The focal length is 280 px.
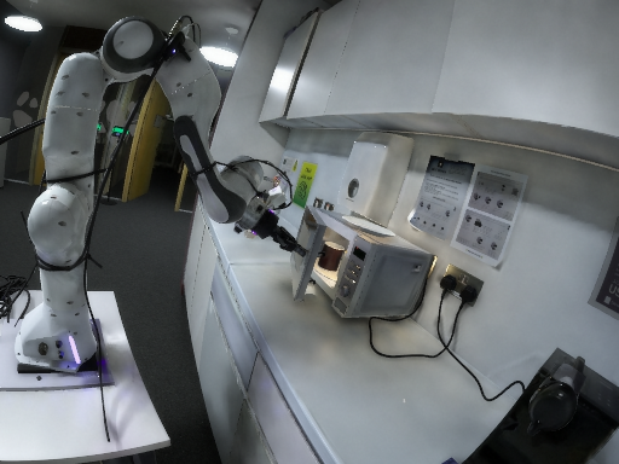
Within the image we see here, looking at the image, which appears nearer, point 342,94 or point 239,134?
point 342,94

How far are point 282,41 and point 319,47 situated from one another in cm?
81.8

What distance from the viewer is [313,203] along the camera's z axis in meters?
1.67

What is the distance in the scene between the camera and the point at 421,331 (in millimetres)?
873

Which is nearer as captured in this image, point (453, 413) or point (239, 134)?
point (453, 413)

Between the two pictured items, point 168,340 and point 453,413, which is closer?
point 453,413

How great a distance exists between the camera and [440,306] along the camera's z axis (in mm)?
832

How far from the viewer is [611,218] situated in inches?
16.24

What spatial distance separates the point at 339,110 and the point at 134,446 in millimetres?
1210

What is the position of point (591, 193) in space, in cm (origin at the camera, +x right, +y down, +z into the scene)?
(72.3, -9.7, 46.5)

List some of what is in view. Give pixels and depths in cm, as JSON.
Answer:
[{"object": "drawer", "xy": [243, 352], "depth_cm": 73.5}, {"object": "cupboard door", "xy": [208, 256], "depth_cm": 133.3}, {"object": "wall cabinet door", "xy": [327, 39], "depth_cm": 125.4}, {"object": "silver microwave", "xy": [394, 284], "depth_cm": 83.8}]

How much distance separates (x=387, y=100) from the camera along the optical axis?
0.82 m

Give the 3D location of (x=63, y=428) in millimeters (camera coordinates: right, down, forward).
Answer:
(-454, 363, 289)

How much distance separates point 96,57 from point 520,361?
46.86 inches

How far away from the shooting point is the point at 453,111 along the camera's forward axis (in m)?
0.59

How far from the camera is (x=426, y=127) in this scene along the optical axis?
36.32 inches

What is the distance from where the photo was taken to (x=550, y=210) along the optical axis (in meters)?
0.57

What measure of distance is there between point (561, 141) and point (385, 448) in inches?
30.58
